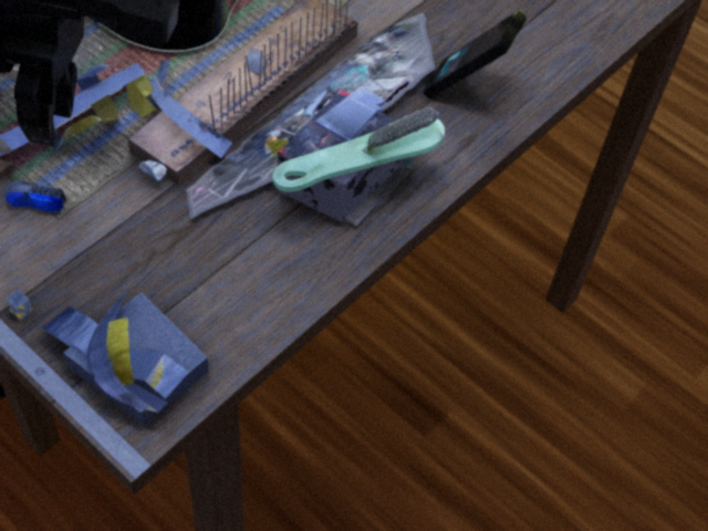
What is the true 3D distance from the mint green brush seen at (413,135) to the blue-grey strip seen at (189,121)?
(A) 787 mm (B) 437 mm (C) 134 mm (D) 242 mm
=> D
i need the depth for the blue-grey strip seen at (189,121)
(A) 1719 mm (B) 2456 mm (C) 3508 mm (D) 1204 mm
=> D
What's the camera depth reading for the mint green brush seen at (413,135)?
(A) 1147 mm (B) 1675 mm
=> A
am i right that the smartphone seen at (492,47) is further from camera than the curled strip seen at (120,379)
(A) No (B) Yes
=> B
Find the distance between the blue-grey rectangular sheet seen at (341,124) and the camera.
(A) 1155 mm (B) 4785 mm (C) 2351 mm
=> A
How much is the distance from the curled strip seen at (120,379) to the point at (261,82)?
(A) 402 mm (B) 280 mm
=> A
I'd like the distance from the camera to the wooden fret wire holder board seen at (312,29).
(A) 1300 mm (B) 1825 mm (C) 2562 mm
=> A
